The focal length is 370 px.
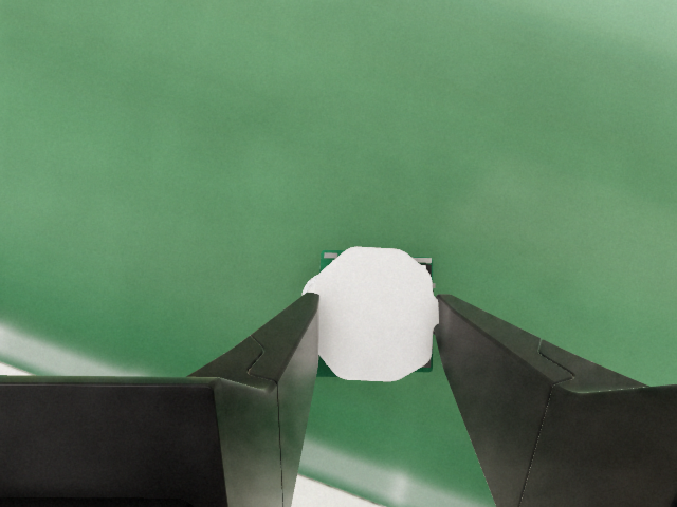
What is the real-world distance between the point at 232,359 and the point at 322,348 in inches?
1.59

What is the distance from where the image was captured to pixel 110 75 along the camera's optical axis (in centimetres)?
18.9

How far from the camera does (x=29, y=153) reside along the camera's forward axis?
178 millimetres

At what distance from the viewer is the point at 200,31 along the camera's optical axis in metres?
0.196

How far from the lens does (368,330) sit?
0.103 metres

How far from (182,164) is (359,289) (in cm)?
12.2

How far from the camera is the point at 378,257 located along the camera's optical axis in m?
0.108

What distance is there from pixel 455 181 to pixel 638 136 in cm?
10.0

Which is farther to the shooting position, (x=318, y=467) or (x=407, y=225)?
(x=407, y=225)

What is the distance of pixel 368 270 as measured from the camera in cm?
10.7

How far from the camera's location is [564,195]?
183mm

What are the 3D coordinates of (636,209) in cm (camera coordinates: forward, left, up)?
(18.2, -14.6, 2.1)

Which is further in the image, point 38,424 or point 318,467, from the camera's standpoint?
point 318,467

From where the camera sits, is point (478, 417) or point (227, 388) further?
point (478, 417)

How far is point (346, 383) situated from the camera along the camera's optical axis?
0.160 meters

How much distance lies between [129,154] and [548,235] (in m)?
0.205

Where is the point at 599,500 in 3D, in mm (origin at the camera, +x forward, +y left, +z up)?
(50, -35, -33)
